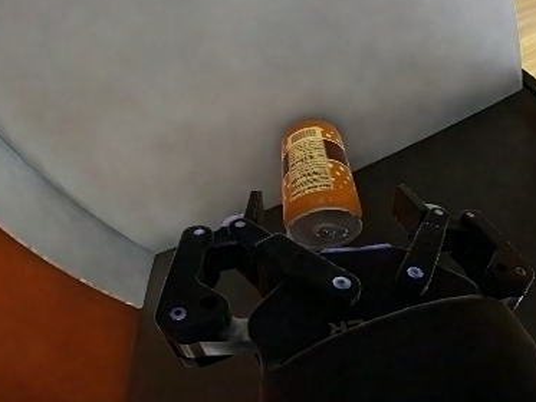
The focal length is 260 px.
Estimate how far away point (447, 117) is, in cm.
22.5
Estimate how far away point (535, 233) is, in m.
0.12
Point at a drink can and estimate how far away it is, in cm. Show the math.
Position in the image: (316, 158)
Edges: (283, 187), (354, 184)
Size in the image = √((354 - 283)² + (187 - 184)²) = 71 px
Actual size ≈ 5.2 cm
Depth = focal length · actual size / size in the image = 260 · 5.2 / 71 = 19.0 cm
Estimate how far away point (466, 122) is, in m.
0.22
